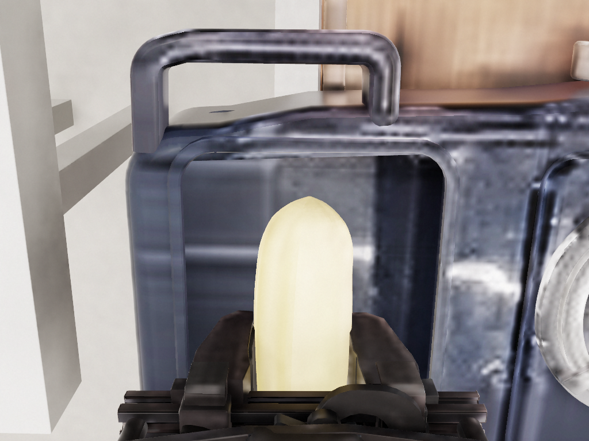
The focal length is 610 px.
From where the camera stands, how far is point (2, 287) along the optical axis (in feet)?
0.794

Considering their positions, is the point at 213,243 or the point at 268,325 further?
the point at 213,243

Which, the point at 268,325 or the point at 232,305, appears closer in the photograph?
the point at 268,325

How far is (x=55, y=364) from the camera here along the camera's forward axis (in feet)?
0.879

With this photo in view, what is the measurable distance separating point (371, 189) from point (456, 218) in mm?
37

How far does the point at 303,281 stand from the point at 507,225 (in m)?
0.065

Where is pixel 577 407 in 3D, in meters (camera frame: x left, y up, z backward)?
(-0.099, -0.065, -0.214)

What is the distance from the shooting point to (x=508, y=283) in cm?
19.4

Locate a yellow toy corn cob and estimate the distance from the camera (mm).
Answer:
(314, 298), 180 mm

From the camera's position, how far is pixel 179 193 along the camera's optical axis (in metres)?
0.183

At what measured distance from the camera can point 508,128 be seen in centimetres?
17.8

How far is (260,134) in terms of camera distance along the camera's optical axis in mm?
180

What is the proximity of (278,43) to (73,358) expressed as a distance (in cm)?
19.4

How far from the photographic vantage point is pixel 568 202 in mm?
189

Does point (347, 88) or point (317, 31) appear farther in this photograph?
point (347, 88)

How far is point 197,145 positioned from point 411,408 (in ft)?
0.307

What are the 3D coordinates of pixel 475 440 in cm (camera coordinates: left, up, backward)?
(-4.4, -5.4, -14.9)

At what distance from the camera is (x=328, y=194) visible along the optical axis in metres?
0.214
